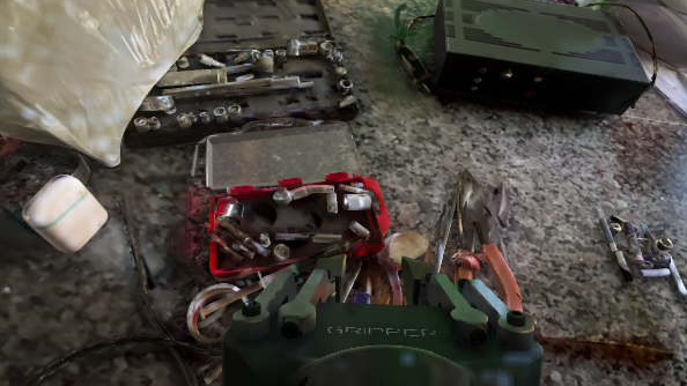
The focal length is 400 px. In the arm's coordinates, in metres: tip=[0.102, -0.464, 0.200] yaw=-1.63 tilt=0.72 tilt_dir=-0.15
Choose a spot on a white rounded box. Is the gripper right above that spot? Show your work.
White rounded box: pixel (53, 219)
Going straight down, the gripper lands at: (353, 322)
Offset right in the picture ≈ -0.252 m
Offset up in the picture ≈ 0.056 m
Picture right, in the arm's axes = (cos(yaw), sin(yaw)) = (cos(-1.63), sin(-1.63)) = (-0.059, -0.998)
Picture up, in the arm's axes = (-sin(yaw), cos(yaw)) = (0.998, -0.059)
Move = offset right × picture right + offset up × picture up = -0.252 × (-0.059, -0.998) + 0.056 × (0.998, -0.059) = (0.071, 0.248) m
New position = tip + move = (0.102, -0.464) + (0.071, 0.248) = (0.173, -0.216) m
Distance to move = √(0.071² + 0.248²) = 0.258 m
Lined up (within 0.02 m)? 0.258 ≥ 0.02, so no
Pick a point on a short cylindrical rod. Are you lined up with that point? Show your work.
Short cylindrical rod: pixel (632, 235)
Going straight down, the gripper lands at: (353, 322)
Offset right in the picture ≈ 0.287 m
Offset up in the picture ≈ 0.103 m
Picture right, in the arm's axes = (cos(yaw), sin(yaw)) = (cos(-1.63), sin(-1.63)) = (-0.059, -0.998)
Picture up, in the arm's axes = (-sin(yaw), cos(yaw)) = (0.998, -0.059)
Move = offset right × picture right + offset up × picture up = 0.287 × (-0.059, -0.998) + 0.103 × (0.998, -0.059) = (0.086, -0.293) m
New position = tip + move = (0.102, -0.464) + (0.086, -0.293) = (0.188, -0.757) m
Distance to move = √(0.086² + (-0.293)²) = 0.305 m
Lined up (within 0.02 m)? 0.305 ≥ 0.02, so no
